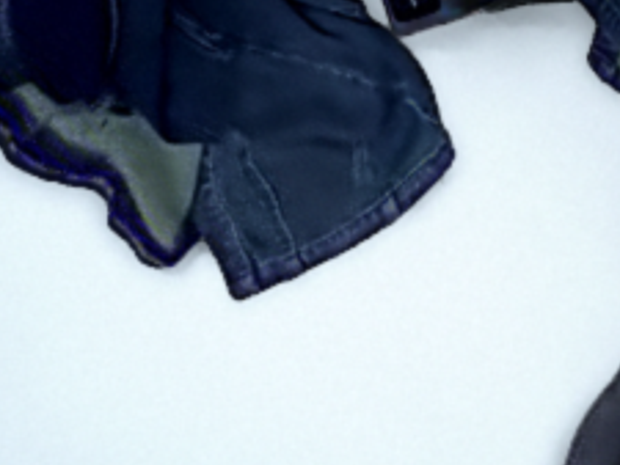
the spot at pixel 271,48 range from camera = 2.4 meters
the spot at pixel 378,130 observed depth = 2.4 meters
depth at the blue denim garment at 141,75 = 2.4 meters
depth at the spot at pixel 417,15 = 2.4 meters
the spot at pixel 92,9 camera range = 2.4 meters
